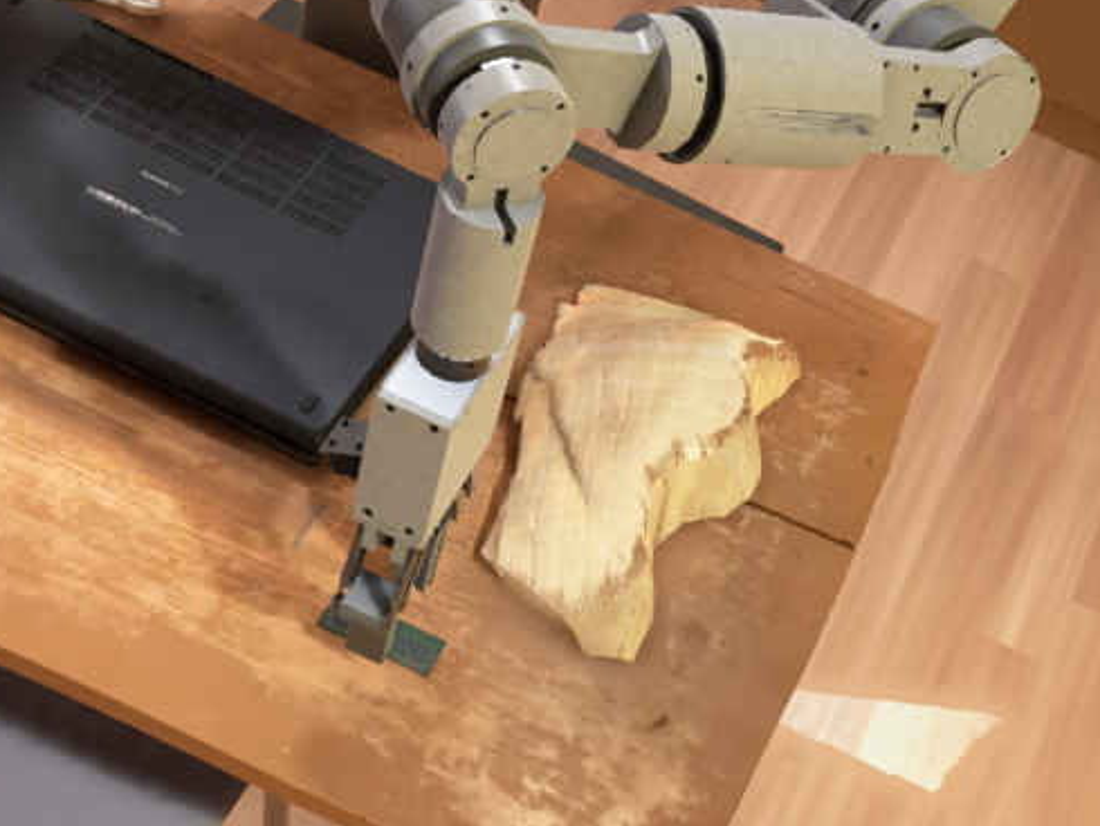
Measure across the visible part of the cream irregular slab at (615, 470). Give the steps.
Actual size ≈ 14.4 cm
Edges: (514, 432), (729, 513)
Apparent size = √((729 − 514)² + (513 − 432)²) = 230 px
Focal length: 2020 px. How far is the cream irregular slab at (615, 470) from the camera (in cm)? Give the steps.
Distance from the camera = focal length × actual size ÷ apparent size = 2020 × 14.4 ÷ 230 = 126.5 cm
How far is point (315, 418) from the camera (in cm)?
120.2
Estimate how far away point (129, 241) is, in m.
1.25
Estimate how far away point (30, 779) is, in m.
1.38
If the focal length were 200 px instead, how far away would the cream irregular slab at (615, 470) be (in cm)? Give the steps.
Distance from the camera = focal length × actual size ÷ apparent size = 200 × 14.4 ÷ 230 = 12.5 cm
